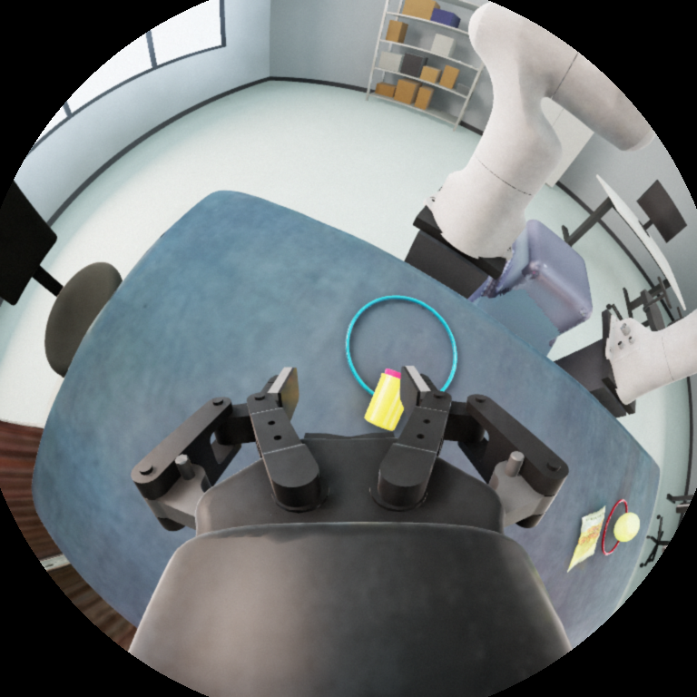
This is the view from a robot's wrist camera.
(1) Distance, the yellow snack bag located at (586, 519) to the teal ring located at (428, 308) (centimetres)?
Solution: approx. 48.1 centimetres
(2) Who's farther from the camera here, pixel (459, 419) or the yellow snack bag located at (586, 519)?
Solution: the yellow snack bag located at (586, 519)
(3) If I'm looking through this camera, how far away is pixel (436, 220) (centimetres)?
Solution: approx. 37.8 centimetres
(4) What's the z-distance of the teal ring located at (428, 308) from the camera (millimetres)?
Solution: approx. 332 millimetres
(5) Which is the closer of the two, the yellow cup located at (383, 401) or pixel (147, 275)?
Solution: the yellow cup located at (383, 401)
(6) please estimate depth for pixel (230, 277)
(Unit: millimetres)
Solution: approx. 317 millimetres
